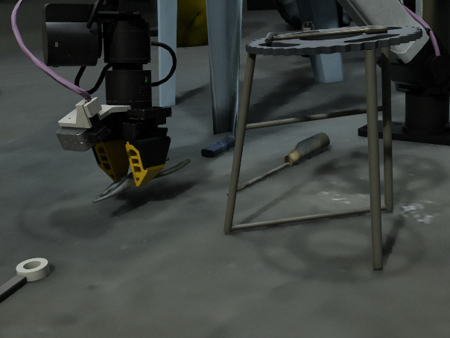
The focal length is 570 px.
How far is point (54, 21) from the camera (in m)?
0.65
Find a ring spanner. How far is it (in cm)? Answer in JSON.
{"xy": [32, 268], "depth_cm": 57.4}
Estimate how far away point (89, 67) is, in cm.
227.4
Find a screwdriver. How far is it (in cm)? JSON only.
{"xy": [317, 145], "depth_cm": 85.7}
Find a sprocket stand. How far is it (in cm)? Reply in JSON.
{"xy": [405, 32], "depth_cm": 50.1}
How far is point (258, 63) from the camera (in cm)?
185.5
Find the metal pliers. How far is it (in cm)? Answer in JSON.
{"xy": [115, 186], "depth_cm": 70.9}
